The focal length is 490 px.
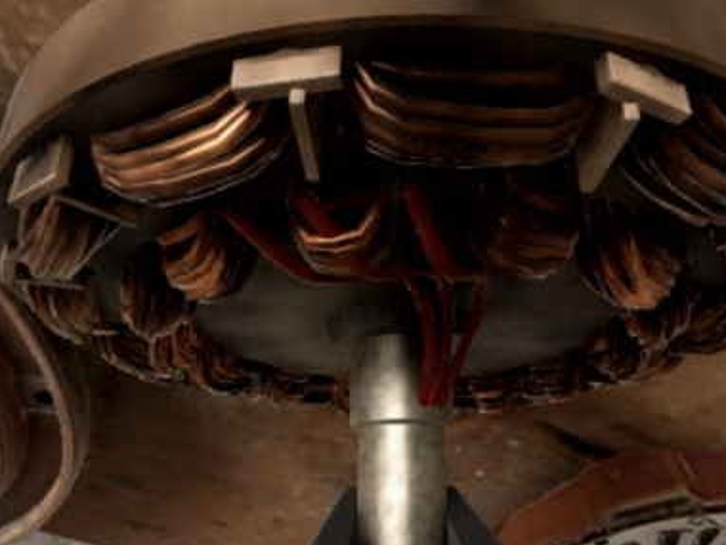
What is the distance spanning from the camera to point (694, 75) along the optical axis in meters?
0.04

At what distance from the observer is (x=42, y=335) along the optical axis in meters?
0.11

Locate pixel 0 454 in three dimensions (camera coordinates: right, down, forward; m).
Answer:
(-0.096, 0.049, 0.129)

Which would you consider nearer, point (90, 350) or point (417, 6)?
point (417, 6)

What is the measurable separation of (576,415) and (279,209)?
0.506 ft

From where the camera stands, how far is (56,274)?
68 millimetres

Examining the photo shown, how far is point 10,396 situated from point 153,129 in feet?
0.38

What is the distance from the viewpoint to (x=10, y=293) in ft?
0.35

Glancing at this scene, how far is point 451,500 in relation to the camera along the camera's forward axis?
0.09m

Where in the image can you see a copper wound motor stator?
(220, 148)

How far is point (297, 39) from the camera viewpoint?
41mm

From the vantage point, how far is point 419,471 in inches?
3.18

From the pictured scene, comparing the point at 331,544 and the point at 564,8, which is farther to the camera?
the point at 331,544

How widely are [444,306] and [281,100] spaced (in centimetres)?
4.1

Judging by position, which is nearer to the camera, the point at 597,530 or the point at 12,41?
the point at 12,41

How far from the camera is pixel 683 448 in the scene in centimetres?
18.5

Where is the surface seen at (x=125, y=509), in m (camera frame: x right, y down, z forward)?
(-0.108, 0.108, 0.216)
